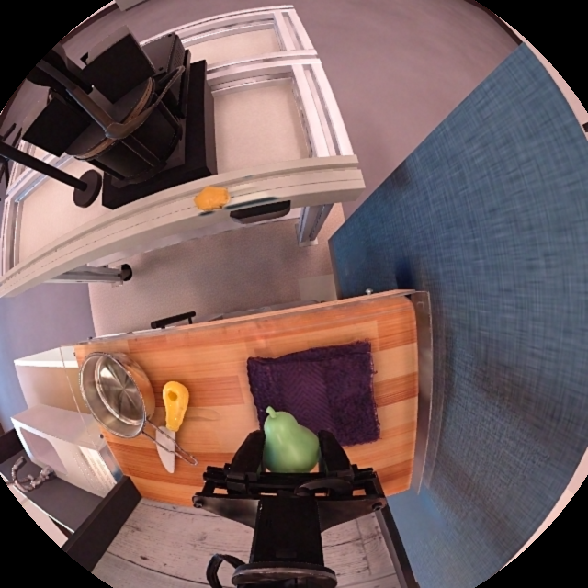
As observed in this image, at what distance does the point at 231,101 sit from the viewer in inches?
9.55

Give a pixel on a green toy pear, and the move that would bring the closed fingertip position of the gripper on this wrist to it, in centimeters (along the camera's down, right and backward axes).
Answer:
[294,448], offset (-1.3, 0.2, 2.7)

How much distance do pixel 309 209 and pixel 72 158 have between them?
0.43 meters

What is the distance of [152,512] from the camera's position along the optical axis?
0.18 m

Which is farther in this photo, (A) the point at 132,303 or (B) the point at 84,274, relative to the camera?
(A) the point at 132,303

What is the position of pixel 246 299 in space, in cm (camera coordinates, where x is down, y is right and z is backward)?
(1.5, -14.4, -71.5)

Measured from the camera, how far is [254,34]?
237 millimetres

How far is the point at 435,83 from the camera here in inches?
27.40

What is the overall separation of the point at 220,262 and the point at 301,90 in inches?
22.60

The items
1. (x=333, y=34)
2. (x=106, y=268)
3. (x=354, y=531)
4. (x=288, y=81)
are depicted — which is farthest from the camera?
(x=333, y=34)

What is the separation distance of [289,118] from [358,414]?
343mm

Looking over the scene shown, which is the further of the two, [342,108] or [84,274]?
[342,108]

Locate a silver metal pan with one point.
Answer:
(113,393)

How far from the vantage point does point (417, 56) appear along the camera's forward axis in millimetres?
688

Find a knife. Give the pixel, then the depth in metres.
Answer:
[177,397], 0.192 metres

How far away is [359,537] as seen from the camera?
150 millimetres

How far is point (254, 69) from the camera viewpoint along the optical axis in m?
0.20

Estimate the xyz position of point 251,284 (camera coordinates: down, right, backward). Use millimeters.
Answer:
(-29, -130, -714)

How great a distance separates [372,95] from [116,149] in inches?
39.93

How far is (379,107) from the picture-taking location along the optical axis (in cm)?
70.0
